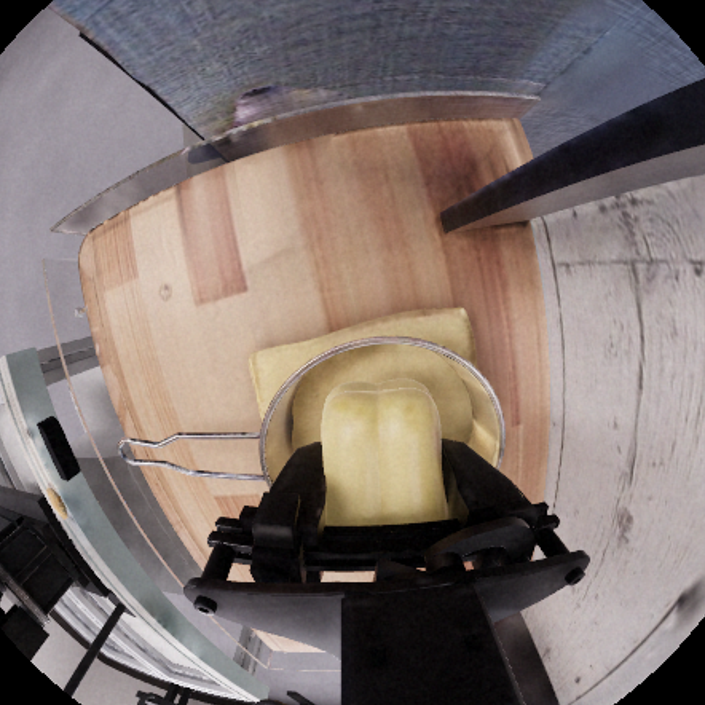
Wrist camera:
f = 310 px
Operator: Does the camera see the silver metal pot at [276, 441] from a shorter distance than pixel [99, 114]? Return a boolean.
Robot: True
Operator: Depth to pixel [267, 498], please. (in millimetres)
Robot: Roughly 72 mm
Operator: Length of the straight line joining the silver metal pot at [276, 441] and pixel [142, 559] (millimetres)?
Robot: Roughly 603 mm
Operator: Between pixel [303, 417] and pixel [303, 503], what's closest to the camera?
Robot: Pixel [303, 503]
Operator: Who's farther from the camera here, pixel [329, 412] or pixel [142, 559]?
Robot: Pixel [142, 559]
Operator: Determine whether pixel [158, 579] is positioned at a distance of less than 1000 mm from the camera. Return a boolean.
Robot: True
